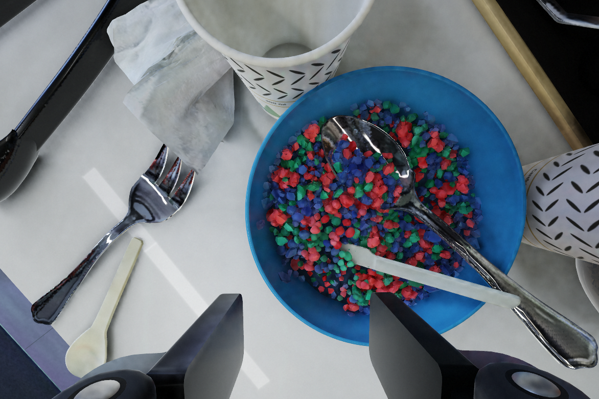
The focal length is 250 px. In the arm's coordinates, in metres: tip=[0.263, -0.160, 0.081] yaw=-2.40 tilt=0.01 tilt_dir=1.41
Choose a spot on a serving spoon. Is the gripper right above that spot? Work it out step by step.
Serving spoon: at (541, 320)
Going straight down, the gripper lands at: (304, 256)
Gap right in the picture ≈ 0.144 m
Gap up in the picture ≈ -0.033 m
Picture right, in the arm's axes = (cos(yaw), sin(yaw)) = (cos(-2.40), sin(-2.40)) = (-0.737, -0.675)
Picture up, in the arm's axes = (-sin(yaw), cos(yaw)) = (0.675, -0.737)
Move = gap right × picture right + gap up × picture up = 0.144 × (-0.737, -0.675) + (-0.033) × (0.675, -0.737) = (-0.128, -0.073) m
Goal = tip + move = (0.263, -0.160) + (-0.128, -0.073) = (0.135, -0.233) m
Distance to move = √((-0.128)² + (-0.073)²) = 0.147 m
Lined up (within 0.02 m)? 0.147 ≥ 0.02, so no
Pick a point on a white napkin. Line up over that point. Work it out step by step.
White napkin: at (177, 58)
Going straight down, the gripper lands at: (304, 256)
Gap right in the picture ≈ -0.081 m
Gap up in the picture ≈ 0.129 m
Picture right, in the arm's axes = (cos(yaw), sin(yaw)) = (cos(-2.40), sin(-2.40)) = (-0.737, -0.675)
Picture up, in the arm's axes = (-sin(yaw), cos(yaw)) = (0.675, -0.737)
Move = gap right × picture right + gap up × picture up = -0.081 × (-0.737, -0.675) + 0.129 × (0.675, -0.737) = (0.147, -0.040) m
Goal = tip + move = (0.263, -0.160) + (0.147, -0.040) = (0.410, -0.200) m
Distance to move = √(0.147² + (-0.040)²) = 0.152 m
Lined up before moving (within 0.02 m)? 0.152 ≥ 0.02, so no
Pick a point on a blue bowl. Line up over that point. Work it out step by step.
Blue bowl: at (407, 83)
Going straight down, the gripper lands at: (304, 256)
Gap right in the picture ≈ 0.064 m
Gap up in the picture ≈ 0.113 m
Picture right, in the arm's axes = (cos(yaw), sin(yaw)) = (cos(-2.40), sin(-2.40)) = (-0.737, -0.675)
Picture up, in the arm's axes = (-sin(yaw), cos(yaw)) = (0.675, -0.737)
Move = gap right × picture right + gap up × picture up = 0.064 × (-0.737, -0.675) + 0.113 × (0.675, -0.737) = (0.029, -0.126) m
Goal = tip + move = (0.263, -0.160) + (0.029, -0.126) = (0.292, -0.286) m
Distance to move = √(0.029² + (-0.126)²) = 0.129 m
Lined up before moving (within 0.02 m)? 0.129 ≥ 0.02, so no
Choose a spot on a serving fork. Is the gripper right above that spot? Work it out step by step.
Serving fork: at (142, 200)
Going straight down, the gripper lands at: (304, 256)
Gap right in the picture ≈ -0.141 m
Gap up in the picture ≈ 0.041 m
Picture right, in the arm's axes = (cos(yaw), sin(yaw)) = (cos(-2.40), sin(-2.40)) = (-0.737, -0.675)
Picture up, in the arm's axes = (-sin(yaw), cos(yaw)) = (0.675, -0.737)
Move = gap right × picture right + gap up × picture up = -0.141 × (-0.737, -0.675) + 0.041 × (0.675, -0.737) = (0.132, 0.065) m
Goal = tip + move = (0.263, -0.160) + (0.132, 0.065) = (0.395, -0.095) m
Distance to move = √(0.132² + 0.065²) = 0.147 m
Lined up (within 0.02 m)? 0.147 ≥ 0.02, so no
